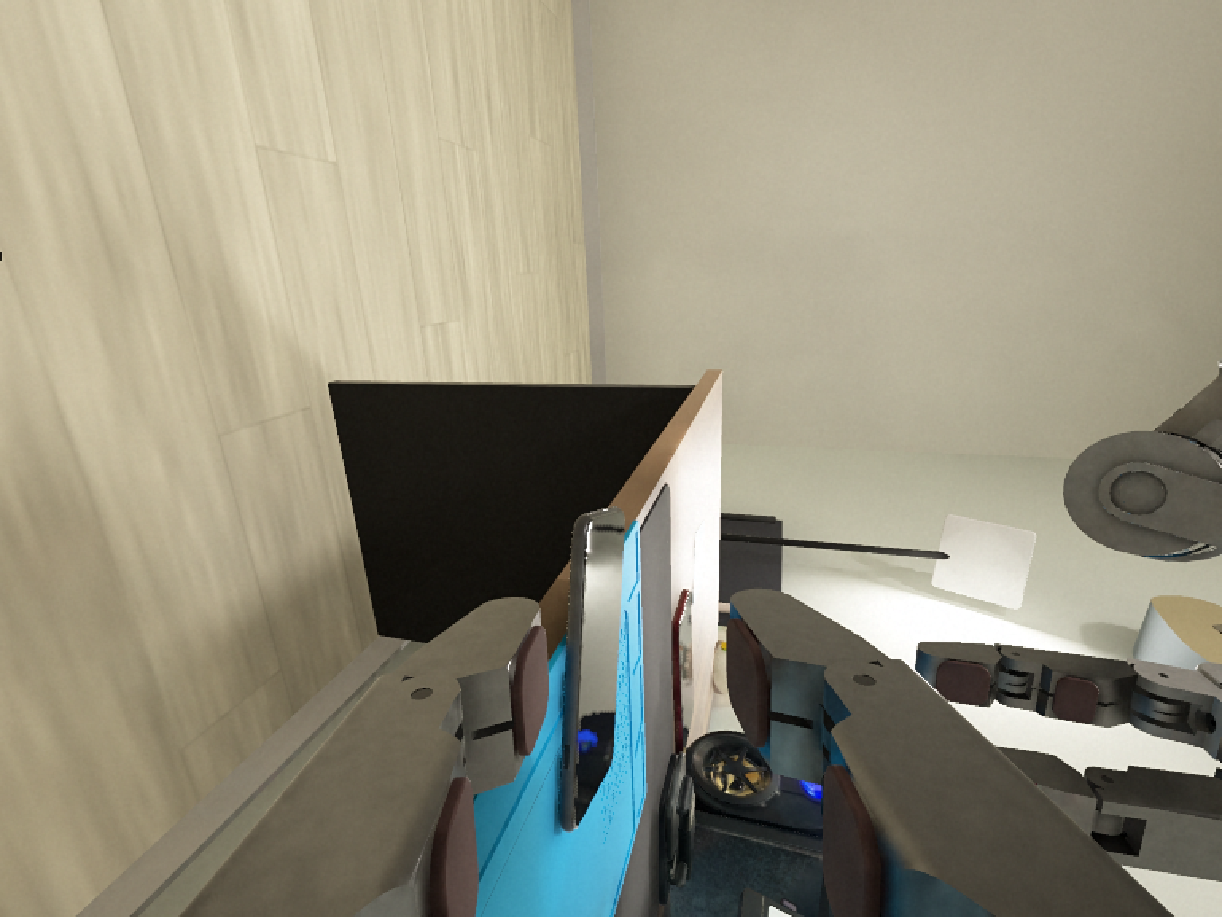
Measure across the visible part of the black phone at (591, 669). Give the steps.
Physical span ≈ 13.7 cm
Edges: (584, 814), (599, 509)
Apparent span = sqrt((599 - 584)^2 + (814 - 509)^2) = 305 px
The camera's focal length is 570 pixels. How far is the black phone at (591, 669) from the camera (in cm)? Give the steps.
Distance from the camera = focal length * physical span / apparent span = 570 * 13.7 / 305 = 25.6 cm
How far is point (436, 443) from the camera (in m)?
1.07
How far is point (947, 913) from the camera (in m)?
0.08
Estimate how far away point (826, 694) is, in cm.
13.2
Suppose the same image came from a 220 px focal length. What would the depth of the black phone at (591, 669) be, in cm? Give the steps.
Distance from the camera = focal length * physical span / apparent span = 220 * 13.7 / 305 = 9.9 cm
